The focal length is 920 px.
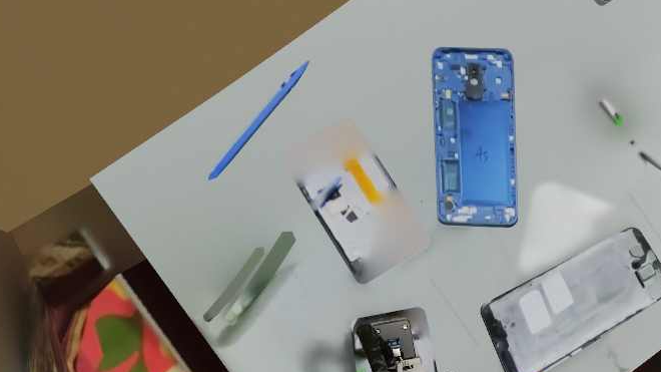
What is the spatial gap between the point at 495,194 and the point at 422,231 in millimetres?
77

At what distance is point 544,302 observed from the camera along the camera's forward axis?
85.0 centimetres

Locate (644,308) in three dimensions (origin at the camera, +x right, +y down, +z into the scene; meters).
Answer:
(0.284, 0.110, 0.845)

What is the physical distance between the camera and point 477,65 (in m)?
0.892

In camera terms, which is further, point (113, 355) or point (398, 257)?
point (113, 355)

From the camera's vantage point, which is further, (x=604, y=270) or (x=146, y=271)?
(x=146, y=271)

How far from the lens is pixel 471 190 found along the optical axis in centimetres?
87.1

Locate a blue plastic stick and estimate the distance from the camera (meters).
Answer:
(224, 159), 0.892 meters

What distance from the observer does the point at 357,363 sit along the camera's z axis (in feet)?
2.786

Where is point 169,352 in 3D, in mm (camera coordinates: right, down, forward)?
(-183, 189, 1051)

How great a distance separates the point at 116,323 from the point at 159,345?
0.057m

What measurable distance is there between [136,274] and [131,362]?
3.94 inches

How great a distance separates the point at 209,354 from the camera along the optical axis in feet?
3.440

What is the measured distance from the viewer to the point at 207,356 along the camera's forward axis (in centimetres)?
104.8

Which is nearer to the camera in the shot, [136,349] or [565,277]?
[565,277]

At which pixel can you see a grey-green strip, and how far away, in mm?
(258, 281), 858 mm

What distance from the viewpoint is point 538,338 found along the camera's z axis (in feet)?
2.771

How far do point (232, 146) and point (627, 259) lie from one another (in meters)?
0.384

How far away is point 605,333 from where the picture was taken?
84.3 centimetres
